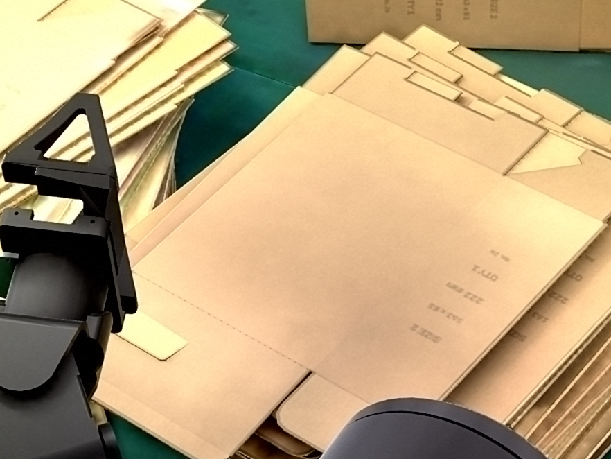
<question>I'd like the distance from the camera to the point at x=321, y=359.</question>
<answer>Depth: 4.8 feet.</answer>
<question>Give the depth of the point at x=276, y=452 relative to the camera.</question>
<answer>4.8 feet or so.</answer>
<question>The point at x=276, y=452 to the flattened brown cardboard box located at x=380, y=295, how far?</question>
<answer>I get 0.4 feet.</answer>
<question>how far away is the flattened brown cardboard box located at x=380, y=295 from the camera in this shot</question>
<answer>4.9 feet.</answer>
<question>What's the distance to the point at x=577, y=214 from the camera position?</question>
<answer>Looks like 5.0 feet.</answer>
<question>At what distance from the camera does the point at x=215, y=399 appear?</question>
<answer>Its depth is about 4.7 feet.</answer>
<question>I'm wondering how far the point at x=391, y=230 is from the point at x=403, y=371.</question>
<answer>Around 0.4 feet, point to point.</answer>
